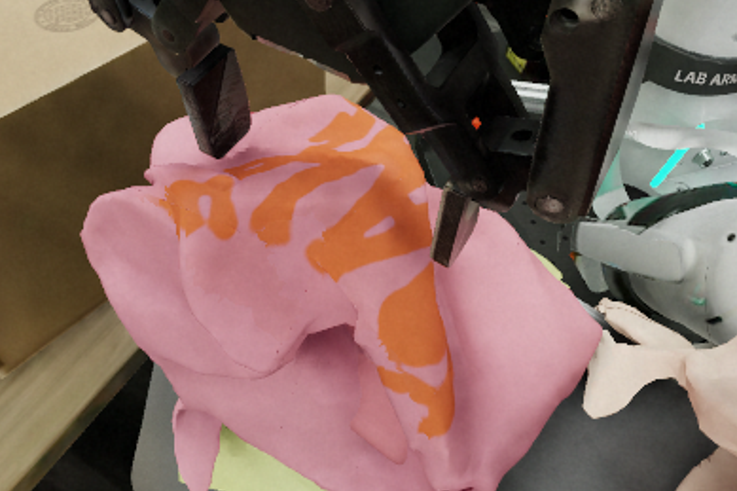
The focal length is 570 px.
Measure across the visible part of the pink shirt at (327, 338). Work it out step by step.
True size: about 16.2 cm
Edge pixels: (145, 185), (499, 483)
Apparent size = sqrt((499 - 145)^2 + (483 - 185)^2) = 463 px
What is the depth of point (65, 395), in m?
0.55
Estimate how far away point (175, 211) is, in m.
0.18
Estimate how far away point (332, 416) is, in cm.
24.8
